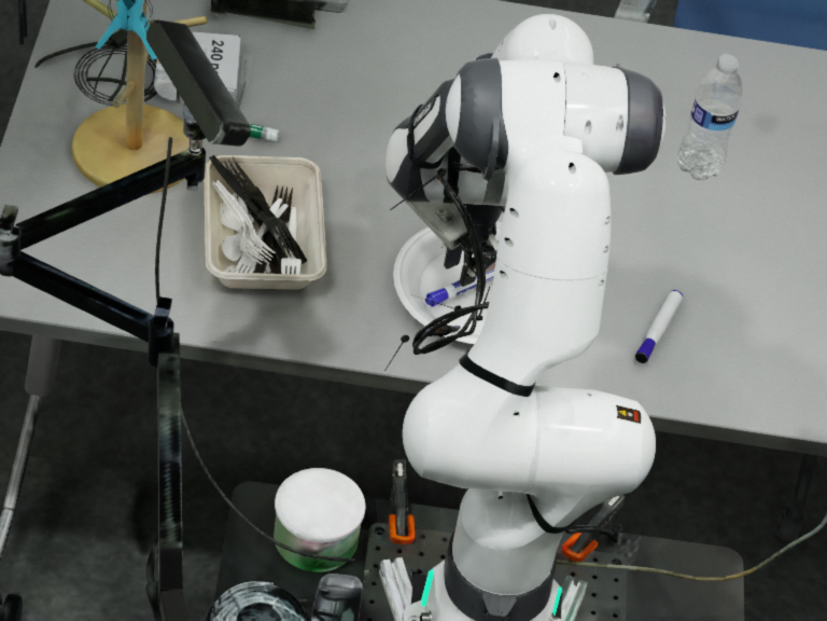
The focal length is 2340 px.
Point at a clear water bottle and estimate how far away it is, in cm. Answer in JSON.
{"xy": [724, 107], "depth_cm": 312.2}
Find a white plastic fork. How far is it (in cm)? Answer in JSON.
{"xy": [255, 239], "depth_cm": 300.1}
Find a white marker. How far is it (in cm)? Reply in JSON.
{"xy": [675, 295], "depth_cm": 304.6}
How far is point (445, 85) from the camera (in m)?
2.55
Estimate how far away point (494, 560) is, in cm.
244.5
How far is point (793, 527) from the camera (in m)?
3.71
